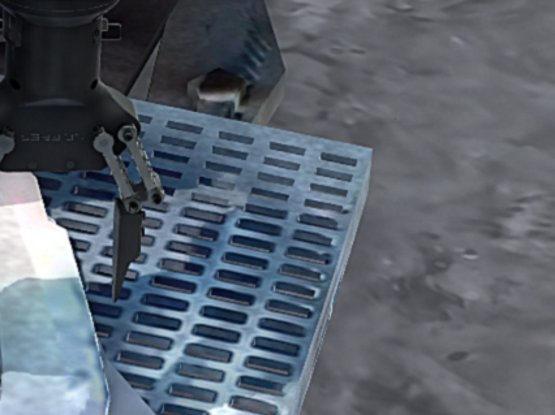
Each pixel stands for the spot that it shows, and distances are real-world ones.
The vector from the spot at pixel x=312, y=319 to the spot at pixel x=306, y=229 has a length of 0.10 m.
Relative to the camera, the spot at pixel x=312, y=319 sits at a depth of 1.40 m.
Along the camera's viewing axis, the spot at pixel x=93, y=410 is 1.29 m out.
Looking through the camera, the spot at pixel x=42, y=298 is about 1.37 m away.
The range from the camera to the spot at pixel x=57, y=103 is 1.22 m.
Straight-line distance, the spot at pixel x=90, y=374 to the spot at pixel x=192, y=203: 0.20 m.
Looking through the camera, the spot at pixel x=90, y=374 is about 1.32 m away.
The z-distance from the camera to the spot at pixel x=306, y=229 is 1.48 m.
